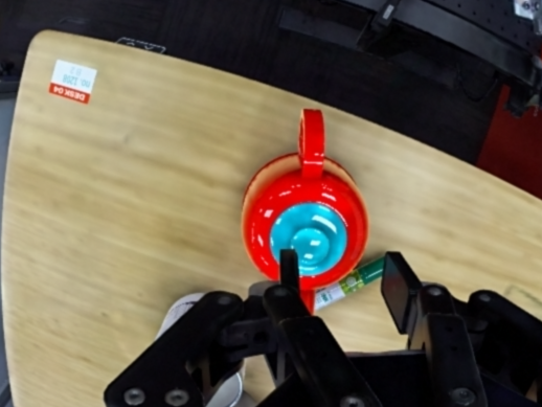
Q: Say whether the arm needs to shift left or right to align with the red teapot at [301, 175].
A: left
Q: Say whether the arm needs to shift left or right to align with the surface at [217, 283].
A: left
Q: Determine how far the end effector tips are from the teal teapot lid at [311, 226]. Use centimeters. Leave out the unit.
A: 9.5
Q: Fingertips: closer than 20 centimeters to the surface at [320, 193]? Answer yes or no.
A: yes
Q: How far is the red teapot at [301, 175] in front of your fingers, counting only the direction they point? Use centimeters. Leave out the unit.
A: 10.4
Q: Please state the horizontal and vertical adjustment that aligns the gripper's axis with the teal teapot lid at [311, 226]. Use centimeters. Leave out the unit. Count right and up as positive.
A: [-0.5, -1.5]
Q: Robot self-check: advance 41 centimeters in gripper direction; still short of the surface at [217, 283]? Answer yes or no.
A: no
